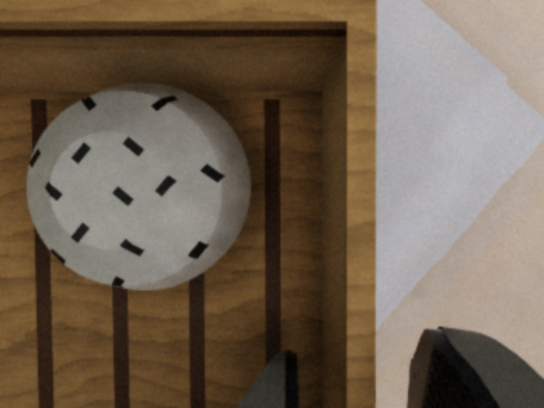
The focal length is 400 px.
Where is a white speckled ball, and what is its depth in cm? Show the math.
Location: (145, 206)
Edge pixels: (138, 82), (138, 289)
Span in pixels = 289 - 82 = 207 px
Real span ≈ 4.4 cm
Depth = focal length * real span / span in pixels = 400 * 4.4 / 207 = 8.5 cm
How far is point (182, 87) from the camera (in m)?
0.101
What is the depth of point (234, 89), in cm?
10.2
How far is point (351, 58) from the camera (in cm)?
6.8
